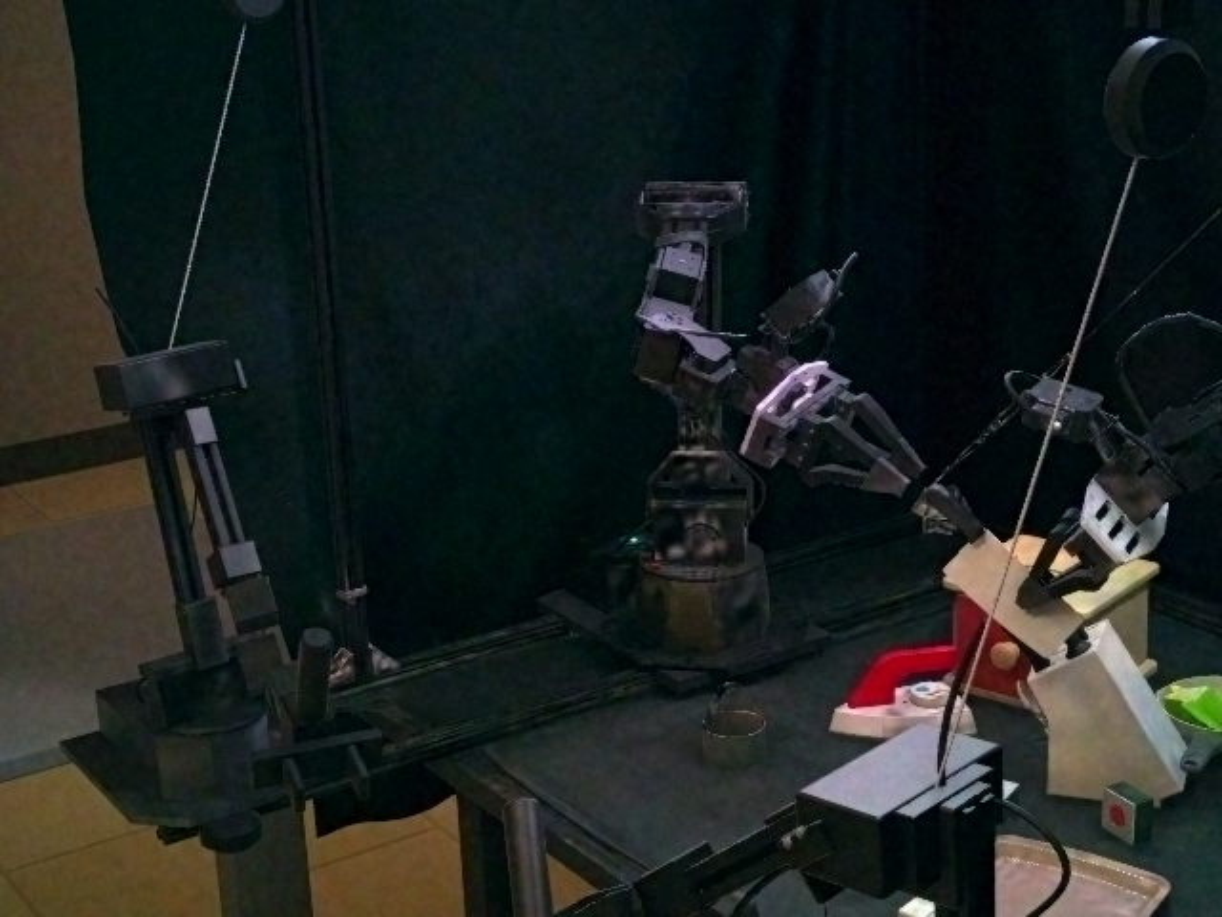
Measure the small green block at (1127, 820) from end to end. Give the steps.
Actual size ≈ 4.7 cm
Edges: (1127, 783), (1127, 842)
Apparent size = 842 − 783 = 59 px
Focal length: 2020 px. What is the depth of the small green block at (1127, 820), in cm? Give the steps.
Distance from the camera = focal length × actual size / apparent size = 2020 × 4.7 / 59 = 160.9 cm
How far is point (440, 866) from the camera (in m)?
3.16
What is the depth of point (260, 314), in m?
1.84
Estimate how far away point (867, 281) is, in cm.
220.4
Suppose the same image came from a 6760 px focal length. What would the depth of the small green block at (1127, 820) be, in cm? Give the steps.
Distance from the camera = focal length × actual size / apparent size = 6760 × 4.7 / 59 = 538.5 cm
